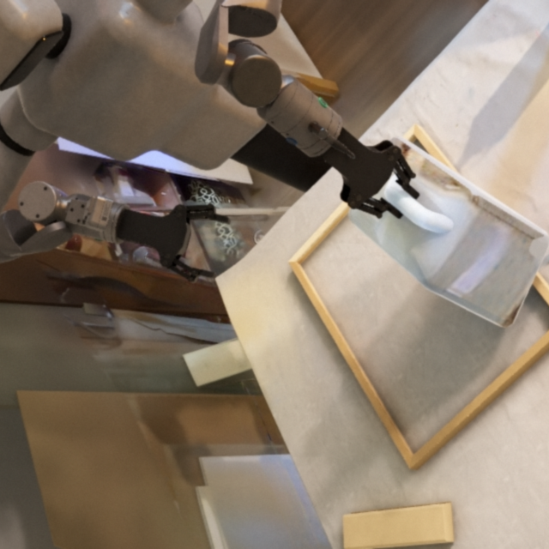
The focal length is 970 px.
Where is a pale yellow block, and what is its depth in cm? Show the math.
Pixel: (360, 528)
Endpoints: (396, 507), (399, 546)
Size in the image = sqrt((399 - 396)^2 + (546 - 507)^2) = 39 px
Real size: about 5.3 cm
Depth = focal length * real size / size in the image = 970 * 5.3 / 39 = 131.8 cm
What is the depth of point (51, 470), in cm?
192.7
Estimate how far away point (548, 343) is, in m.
1.286
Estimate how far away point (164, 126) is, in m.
1.563
